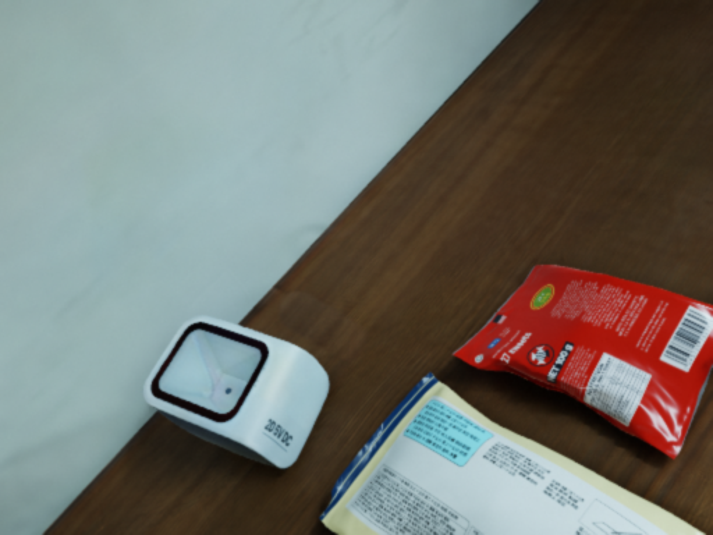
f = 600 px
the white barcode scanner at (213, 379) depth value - 52.3cm.
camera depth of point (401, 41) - 66.3cm.
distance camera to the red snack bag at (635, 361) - 39.2cm.
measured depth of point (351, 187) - 67.9cm.
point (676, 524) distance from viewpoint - 32.9cm.
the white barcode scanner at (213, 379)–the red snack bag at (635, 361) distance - 33.4cm.
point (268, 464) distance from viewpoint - 48.2cm.
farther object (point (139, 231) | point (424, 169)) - Point (424, 169).
